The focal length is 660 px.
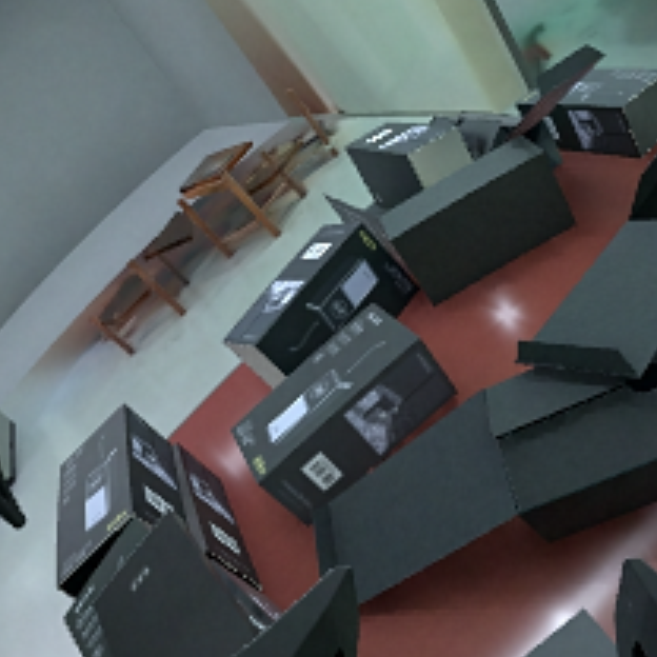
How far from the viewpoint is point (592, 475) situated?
0.35m

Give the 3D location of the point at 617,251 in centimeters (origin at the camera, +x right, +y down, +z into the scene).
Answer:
(20.9, -6.3, 45.4)

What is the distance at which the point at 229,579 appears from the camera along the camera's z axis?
1.522 ft

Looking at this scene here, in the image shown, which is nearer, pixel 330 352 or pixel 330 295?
pixel 330 352

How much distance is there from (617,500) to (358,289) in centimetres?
38.6

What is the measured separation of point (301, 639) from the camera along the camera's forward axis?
79mm

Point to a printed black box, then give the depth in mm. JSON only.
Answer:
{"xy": [374, 412], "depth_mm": 544}

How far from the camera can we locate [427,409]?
0.56m

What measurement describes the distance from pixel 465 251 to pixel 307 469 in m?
0.28

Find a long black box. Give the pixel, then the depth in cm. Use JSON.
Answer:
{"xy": [437, 491], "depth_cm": 42.2}

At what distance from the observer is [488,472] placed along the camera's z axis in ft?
1.29

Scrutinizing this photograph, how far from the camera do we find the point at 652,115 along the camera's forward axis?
2.190ft

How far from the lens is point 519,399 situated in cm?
39.5

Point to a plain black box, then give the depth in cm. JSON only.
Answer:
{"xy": [494, 222], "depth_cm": 64.3}

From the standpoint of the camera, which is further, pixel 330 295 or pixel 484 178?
pixel 330 295

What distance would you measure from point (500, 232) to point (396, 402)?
0.22m

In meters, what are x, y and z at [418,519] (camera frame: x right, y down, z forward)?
(0.059, 0.128, 0.427)

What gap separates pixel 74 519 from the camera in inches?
20.97

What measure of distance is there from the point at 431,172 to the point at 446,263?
0.24 meters
